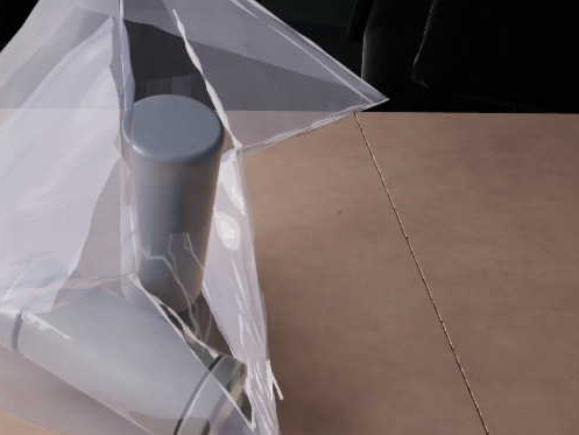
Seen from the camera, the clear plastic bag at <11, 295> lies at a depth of 18.6 cm.
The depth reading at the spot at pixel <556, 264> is 41.5 cm.
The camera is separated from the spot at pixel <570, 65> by 83.3 cm.
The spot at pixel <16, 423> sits 28.0 cm from the camera.
